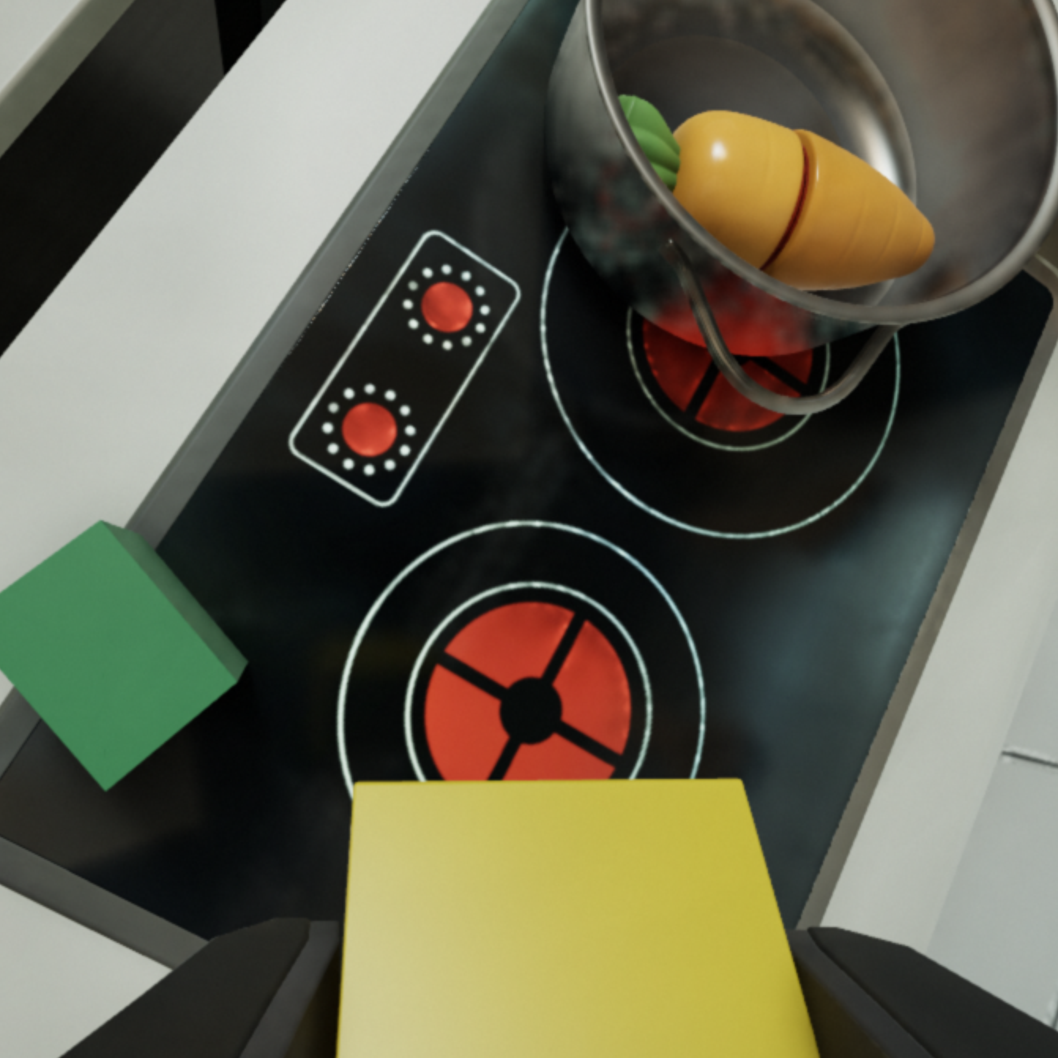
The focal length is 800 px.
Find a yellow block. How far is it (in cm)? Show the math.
Pixel: (514, 918)
Edge pixels: (339, 1014), (805, 1003)
Size in pixels = √((805 − 339)² + (1014 − 1003)²) = 466 px
Actual size ≈ 4.0 cm
Depth = focal length × actual size ÷ size in pixels = 800 × 4.0 ÷ 466 = 6.9 cm
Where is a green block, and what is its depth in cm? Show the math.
Pixel: (84, 645)
Edge pixels: (38, 564), (178, 730)
Size in pixels = √((178 − 38)² + (730 − 564)²) = 217 px
Actual size ≈ 3.7 cm
Depth = focal length × actual size ÷ size in pixels = 800 × 3.7 ÷ 217 = 13.6 cm
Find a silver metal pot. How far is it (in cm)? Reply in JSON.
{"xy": [844, 8], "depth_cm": 22.3}
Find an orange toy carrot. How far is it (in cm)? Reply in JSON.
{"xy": [842, 207], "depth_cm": 18.4}
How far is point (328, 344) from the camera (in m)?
0.191
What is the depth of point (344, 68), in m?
0.204
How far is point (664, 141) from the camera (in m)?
0.183
